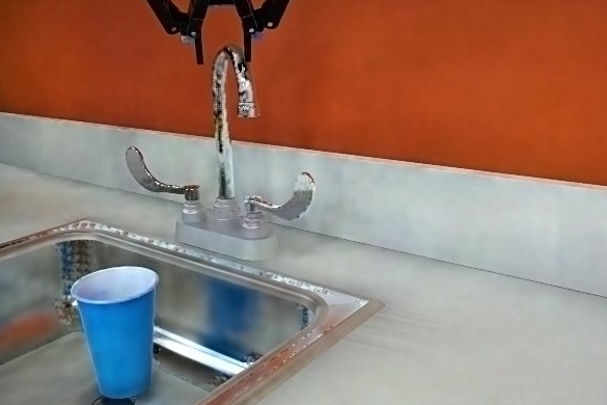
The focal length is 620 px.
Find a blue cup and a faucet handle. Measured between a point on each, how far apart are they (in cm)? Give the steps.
Blue cup: pixel (120, 369), depth ≈ 63.3 cm
Faucet handle: pixel (305, 182), depth ≈ 63.6 cm
Gap across the image ≈ 26.9 cm
Depth gap = 63.6 − 63.3 = 0.3 cm
Total distance = √(gap across the image² + depth gap²) = √(26.9² + 0.3²) = 26.9 cm
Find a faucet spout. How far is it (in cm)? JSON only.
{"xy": [218, 73], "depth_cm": 70.5}
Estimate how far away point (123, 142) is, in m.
0.997
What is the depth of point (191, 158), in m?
0.904
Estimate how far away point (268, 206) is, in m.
0.687
